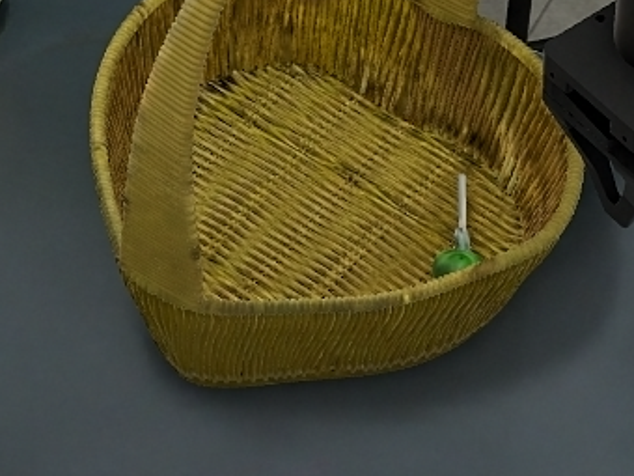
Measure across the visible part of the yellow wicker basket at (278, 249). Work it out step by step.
Real span: about 24.5 cm
Opposite edges: (91, 163), (521, 41)
Span in pixels = sqrt((521 - 91)^2 + (163 - 41)^2) = 447 px
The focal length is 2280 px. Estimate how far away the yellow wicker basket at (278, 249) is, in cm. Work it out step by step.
Depth = focal length * real span / span in pixels = 2280 * 24.5 / 447 = 125.0 cm
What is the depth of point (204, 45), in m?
0.988
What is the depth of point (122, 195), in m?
1.204
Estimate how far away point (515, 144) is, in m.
1.244
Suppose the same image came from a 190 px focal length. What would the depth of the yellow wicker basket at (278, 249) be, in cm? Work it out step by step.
Depth = focal length * real span / span in pixels = 190 * 24.5 / 447 = 10.4 cm
